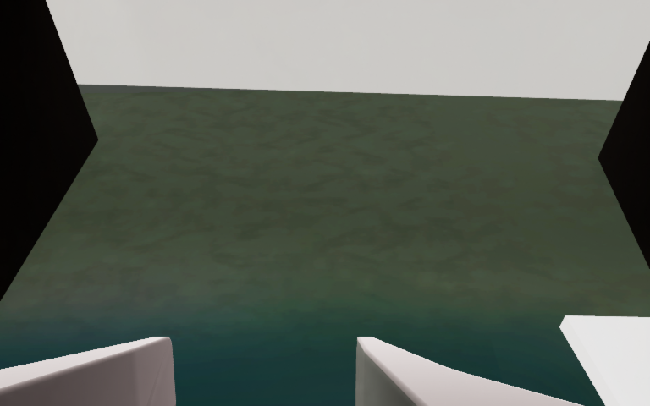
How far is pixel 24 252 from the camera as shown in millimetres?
919

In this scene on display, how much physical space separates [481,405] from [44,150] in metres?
1.066

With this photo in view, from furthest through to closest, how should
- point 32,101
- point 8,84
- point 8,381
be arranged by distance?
point 32,101 → point 8,84 → point 8,381

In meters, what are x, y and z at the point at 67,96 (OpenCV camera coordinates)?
(-0.496, -0.206, 1.032)

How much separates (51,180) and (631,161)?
3.479 feet

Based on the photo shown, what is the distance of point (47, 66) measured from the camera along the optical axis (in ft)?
3.161

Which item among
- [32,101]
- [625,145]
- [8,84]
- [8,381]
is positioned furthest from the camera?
[625,145]

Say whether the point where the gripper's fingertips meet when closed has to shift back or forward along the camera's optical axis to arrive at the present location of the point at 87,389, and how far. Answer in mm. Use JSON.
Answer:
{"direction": "back", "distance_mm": 31}

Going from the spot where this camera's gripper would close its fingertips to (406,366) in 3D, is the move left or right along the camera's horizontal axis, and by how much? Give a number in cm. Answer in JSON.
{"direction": "right", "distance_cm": 1.8}

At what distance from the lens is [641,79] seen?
947 mm

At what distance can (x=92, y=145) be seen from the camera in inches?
44.84

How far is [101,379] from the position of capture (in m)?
0.060

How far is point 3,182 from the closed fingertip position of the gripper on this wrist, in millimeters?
921

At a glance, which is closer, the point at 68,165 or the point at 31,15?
the point at 31,15

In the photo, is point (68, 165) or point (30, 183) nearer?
point (30, 183)

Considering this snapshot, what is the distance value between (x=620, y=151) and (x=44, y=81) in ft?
3.497

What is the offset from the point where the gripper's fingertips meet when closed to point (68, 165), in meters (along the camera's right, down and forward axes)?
(-0.491, -0.102, 0.961)

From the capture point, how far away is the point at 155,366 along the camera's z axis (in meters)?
0.078

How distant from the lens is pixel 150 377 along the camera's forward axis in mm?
75

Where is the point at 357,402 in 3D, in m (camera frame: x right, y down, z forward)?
(0.005, 0.031, 0.084)

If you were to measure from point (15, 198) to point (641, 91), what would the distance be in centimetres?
108.9

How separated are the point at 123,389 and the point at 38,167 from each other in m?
1.009

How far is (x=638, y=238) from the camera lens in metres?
0.934

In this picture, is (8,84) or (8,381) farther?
(8,84)

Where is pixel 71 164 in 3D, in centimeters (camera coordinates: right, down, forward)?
(-50.0, -7.6, 105.7)

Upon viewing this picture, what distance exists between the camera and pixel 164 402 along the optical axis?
0.082 m

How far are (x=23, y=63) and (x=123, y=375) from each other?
38.91 inches
